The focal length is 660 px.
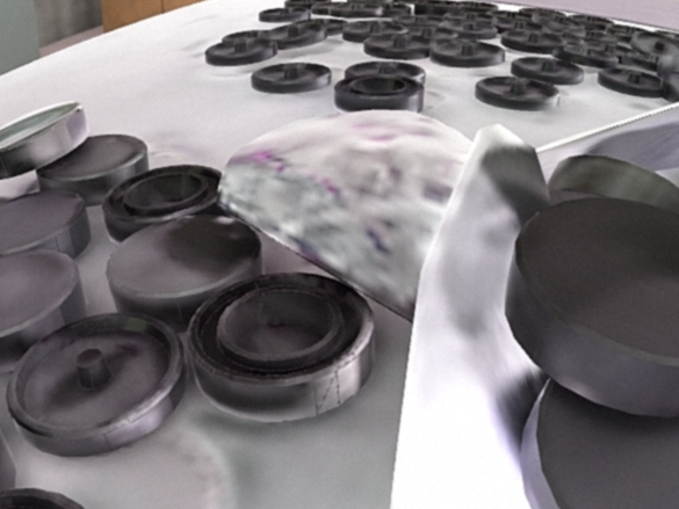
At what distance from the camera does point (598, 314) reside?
0.07m

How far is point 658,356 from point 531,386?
0.102 ft

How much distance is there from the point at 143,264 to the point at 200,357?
0.114 feet

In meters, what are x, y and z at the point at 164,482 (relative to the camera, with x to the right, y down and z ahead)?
(-0.028, 0.034, 0.097)

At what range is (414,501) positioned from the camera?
0.248ft

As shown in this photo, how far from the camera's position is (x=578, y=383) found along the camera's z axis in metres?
0.07

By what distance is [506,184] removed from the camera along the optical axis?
112 millimetres

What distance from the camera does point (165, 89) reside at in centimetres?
28.7

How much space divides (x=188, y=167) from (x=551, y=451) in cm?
13.7

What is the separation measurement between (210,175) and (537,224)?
4.52 inches

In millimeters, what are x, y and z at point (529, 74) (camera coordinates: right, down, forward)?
(83, -83, 284)

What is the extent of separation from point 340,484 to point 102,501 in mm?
37

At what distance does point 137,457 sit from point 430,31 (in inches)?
12.06

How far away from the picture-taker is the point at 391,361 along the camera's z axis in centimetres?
12.0

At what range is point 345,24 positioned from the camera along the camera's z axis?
374 millimetres

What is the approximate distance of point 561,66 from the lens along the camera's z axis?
303 millimetres

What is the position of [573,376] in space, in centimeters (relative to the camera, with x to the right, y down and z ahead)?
(2.6, 1.3, 6.9)

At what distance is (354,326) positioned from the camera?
118 millimetres
